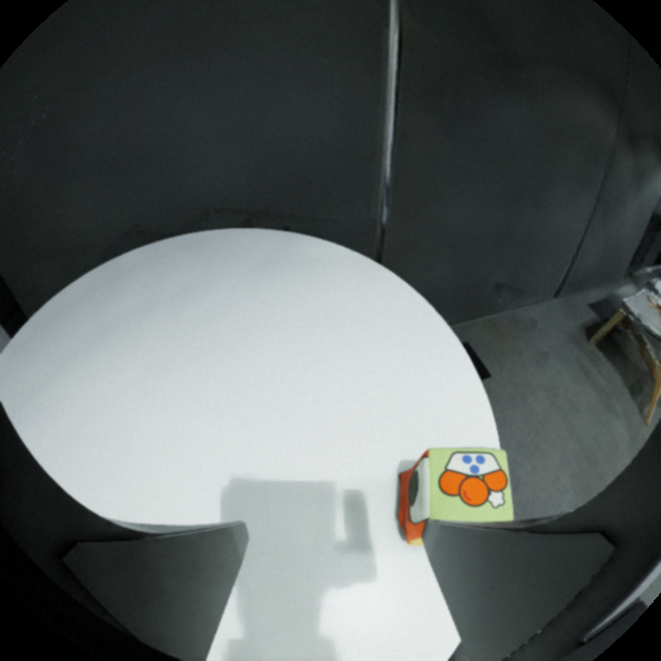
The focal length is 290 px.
Prompt: Depth reading at the chair at (642, 322)? In centimetres, please.
Response: 97.0 centimeters

Prompt: distance from camera to point (312, 512)? In centimetres, please.
Response: 24.8 centimeters

Prompt: Is point (440, 240) located more distant from the camera compared to point (403, 159)?
Response: yes

Prompt: Quick one: depth of point (373, 113)? In centimetres, please.
Response: 64.7 centimeters

Prompt: Give the depth of point (153, 60) relative to the camera. In centimetres, please.
Response: 39.0 centimeters

